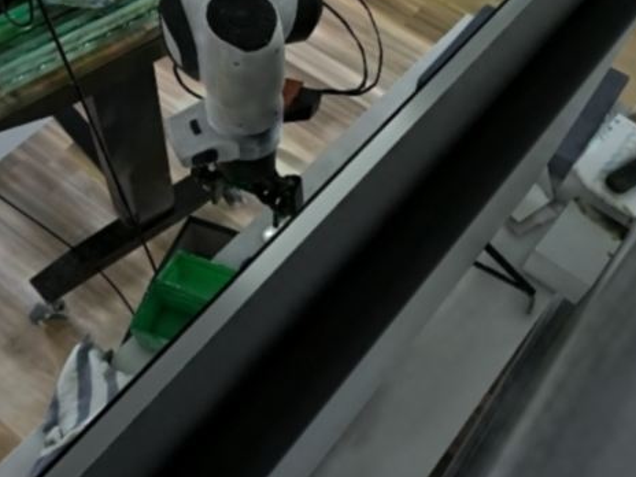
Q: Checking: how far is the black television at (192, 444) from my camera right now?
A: Somewhere near 47.5 cm.
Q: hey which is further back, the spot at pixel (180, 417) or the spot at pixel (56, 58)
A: My answer is the spot at pixel (56, 58).
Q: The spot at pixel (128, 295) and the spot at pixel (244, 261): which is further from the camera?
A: It's the spot at pixel (128, 295).
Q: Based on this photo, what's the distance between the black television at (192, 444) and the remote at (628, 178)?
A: 87.1 cm
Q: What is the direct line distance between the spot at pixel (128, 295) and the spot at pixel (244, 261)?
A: I get 73.4 cm.
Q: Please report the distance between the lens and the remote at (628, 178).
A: 109.3 cm.
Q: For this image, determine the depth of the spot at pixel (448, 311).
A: Close to 107.3 cm.
